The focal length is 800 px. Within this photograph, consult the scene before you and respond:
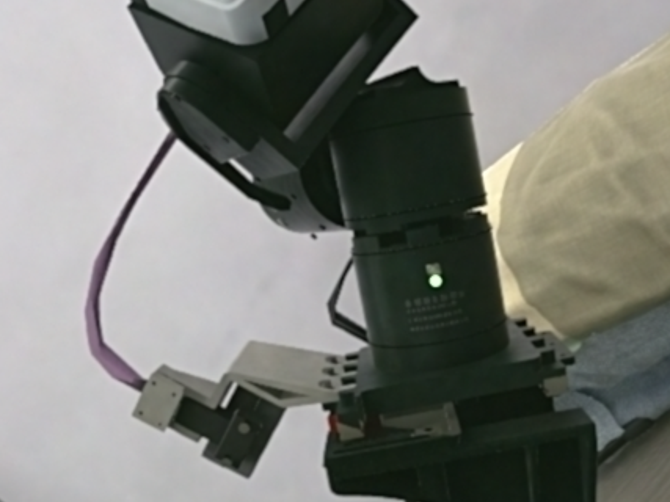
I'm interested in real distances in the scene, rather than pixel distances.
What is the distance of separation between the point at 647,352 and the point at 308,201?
327 millimetres

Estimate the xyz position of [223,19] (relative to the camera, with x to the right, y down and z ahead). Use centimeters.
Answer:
(-3.4, -7.0, 23.4)

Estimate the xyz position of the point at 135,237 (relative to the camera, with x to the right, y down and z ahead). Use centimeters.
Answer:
(-24.8, -2.0, 97.2)

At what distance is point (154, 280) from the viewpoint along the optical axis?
978mm

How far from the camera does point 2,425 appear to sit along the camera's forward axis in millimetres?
1058

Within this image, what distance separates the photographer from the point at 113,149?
958 millimetres

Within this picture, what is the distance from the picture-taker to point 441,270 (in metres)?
0.290

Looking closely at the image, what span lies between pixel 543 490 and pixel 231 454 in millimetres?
125

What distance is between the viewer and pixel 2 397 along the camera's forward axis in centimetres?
104.9

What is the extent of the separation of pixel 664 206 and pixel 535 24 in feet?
1.442

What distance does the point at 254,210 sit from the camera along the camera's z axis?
3.086 feet

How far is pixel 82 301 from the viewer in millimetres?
1000

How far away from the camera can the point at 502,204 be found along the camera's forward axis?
1.876ft

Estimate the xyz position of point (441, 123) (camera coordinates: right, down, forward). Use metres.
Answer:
(0.038, -0.047, 0.288)

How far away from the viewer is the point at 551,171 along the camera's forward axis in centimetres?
55.2

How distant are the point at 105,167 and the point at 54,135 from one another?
8.5 centimetres
